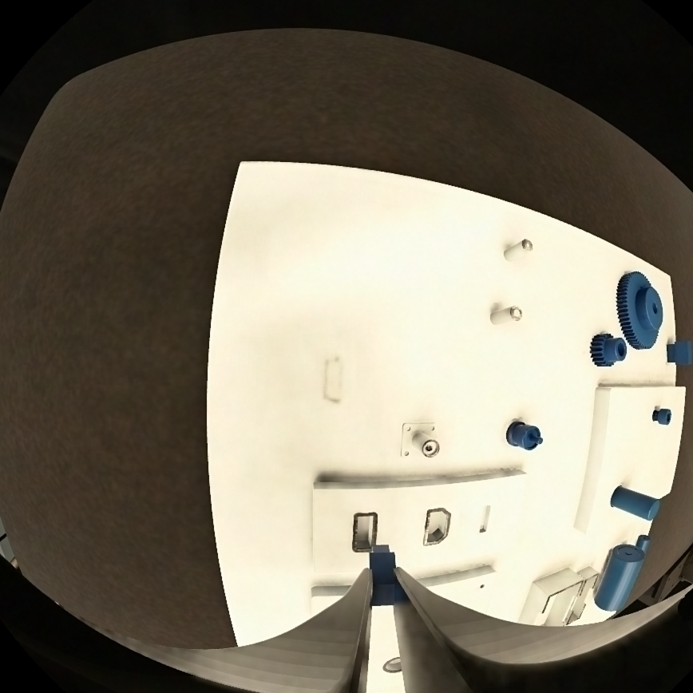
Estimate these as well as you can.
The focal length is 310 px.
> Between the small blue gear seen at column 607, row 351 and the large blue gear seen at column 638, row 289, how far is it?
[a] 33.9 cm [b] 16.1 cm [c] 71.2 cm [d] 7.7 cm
d
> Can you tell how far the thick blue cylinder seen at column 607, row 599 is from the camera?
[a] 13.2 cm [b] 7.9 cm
a
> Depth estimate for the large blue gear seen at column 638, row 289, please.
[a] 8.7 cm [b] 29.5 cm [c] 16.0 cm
c
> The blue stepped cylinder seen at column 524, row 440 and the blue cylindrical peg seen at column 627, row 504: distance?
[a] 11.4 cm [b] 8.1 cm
a
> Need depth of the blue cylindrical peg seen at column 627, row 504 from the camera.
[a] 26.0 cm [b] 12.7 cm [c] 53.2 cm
b
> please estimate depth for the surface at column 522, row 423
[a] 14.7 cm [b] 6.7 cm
a
